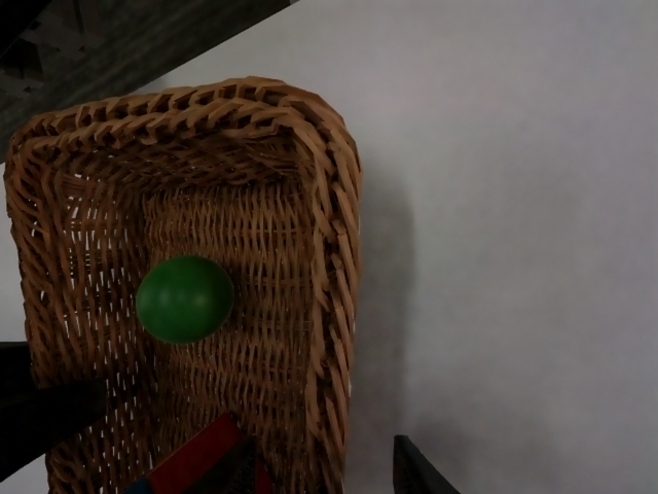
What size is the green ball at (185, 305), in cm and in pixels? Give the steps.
True size ≈ 4.1 cm
Edge pixels: (185, 255), (185, 343)
Size in pixels = 343 − 255 = 88 px
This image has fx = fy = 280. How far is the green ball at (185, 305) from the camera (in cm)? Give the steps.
Depth = focal length × true size / size in pixels = 280 × 4.1 / 88 = 13.0 cm
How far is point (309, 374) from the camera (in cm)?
9.5
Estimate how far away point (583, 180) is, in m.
0.113
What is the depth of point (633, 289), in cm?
11.2
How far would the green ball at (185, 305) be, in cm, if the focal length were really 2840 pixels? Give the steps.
Depth = focal length × true size / size in pixels = 2840 × 4.1 / 88 = 132.3 cm
